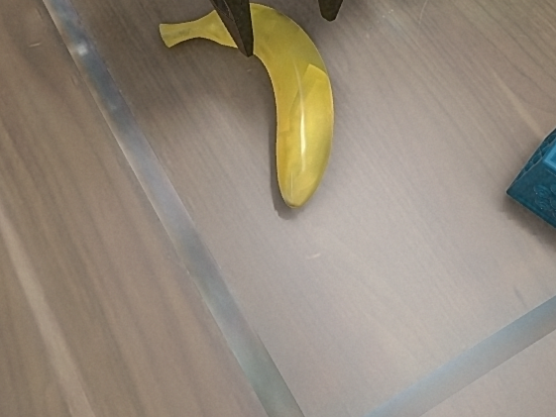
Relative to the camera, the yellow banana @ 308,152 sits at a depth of 36.1 cm.
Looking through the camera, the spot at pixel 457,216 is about 38.4 cm away.
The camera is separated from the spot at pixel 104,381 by 34.5 cm.
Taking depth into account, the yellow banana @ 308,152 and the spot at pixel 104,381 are 18.2 cm apart.
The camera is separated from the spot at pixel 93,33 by 42.1 cm.
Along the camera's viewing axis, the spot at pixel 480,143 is 40.2 cm out.
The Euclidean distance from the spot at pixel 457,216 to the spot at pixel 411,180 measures 3.7 cm.
